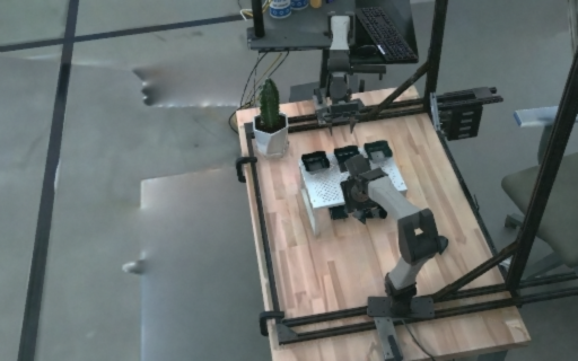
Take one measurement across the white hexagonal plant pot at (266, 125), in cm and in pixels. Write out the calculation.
Physical size ≈ 11.9 cm
Edge pixels: (255, 116), (286, 116)
Size in the image = 286 − 255 = 31 px
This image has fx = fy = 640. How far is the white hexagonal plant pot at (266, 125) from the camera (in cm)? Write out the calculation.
Depth = focal length × physical size ÷ size in the image = 640 × 11.9 ÷ 31 = 245.7 cm
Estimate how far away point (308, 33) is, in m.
2.79
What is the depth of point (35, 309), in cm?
305.2
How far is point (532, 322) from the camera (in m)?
2.86
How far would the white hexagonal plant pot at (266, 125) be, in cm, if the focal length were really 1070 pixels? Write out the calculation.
Depth = focal length × physical size ÷ size in the image = 1070 × 11.9 ÷ 31 = 410.7 cm
